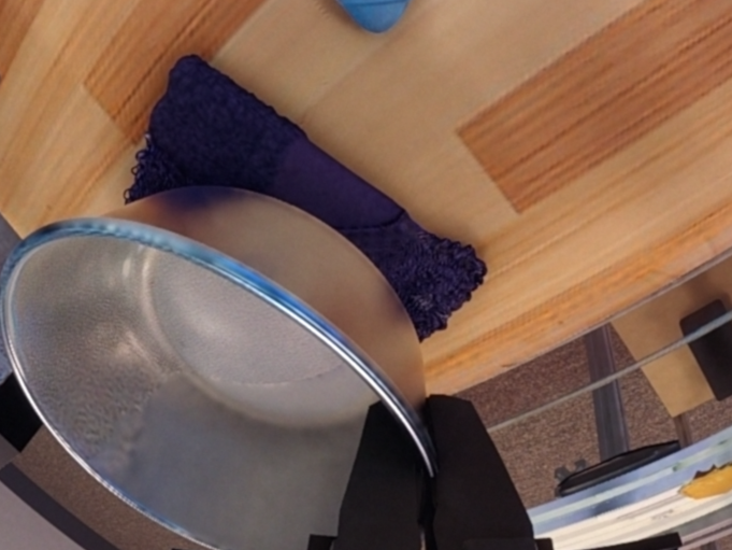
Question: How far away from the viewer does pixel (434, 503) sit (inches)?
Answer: roughly 4 in

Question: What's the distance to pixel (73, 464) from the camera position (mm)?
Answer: roughly 1556 mm

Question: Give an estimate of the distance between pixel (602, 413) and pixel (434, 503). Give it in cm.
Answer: roughly 33 cm

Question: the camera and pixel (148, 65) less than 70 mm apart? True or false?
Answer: false

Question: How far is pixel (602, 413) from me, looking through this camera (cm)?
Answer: roughly 37 cm

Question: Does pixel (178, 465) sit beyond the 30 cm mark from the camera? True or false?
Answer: false

